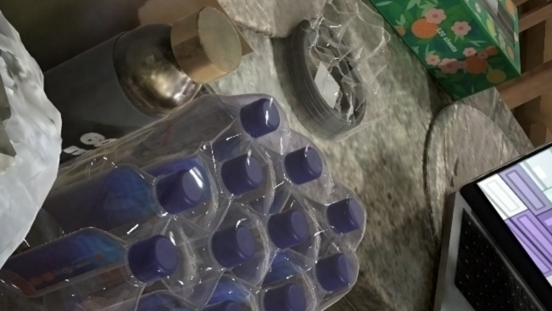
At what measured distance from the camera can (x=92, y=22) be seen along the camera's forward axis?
82.3 cm

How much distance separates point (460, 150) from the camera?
4.299 ft

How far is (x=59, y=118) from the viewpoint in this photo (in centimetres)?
70.0

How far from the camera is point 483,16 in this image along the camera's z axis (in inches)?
50.02

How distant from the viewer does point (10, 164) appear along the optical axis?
21.18 inches

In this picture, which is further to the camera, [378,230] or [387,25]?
[387,25]

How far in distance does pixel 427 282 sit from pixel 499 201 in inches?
6.34

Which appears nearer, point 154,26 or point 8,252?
point 8,252

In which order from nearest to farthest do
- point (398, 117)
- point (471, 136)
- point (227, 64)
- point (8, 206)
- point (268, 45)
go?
point (8, 206) < point (227, 64) < point (268, 45) < point (398, 117) < point (471, 136)

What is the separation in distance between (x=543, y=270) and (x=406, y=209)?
24.7cm

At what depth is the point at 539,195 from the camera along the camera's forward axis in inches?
48.65

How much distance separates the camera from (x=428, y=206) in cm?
119.5

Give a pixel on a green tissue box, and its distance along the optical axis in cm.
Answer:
(415, 0), 123.8 cm

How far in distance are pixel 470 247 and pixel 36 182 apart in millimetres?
683

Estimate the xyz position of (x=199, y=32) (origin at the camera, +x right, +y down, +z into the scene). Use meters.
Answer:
(-0.051, -0.082, 0.726)

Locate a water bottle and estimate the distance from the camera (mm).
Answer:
[60, 302], 706 mm

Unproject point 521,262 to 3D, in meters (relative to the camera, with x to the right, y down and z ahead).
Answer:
(0.291, 0.127, 1.297)

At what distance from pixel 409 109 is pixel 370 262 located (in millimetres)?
254

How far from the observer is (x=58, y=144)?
0.674 m
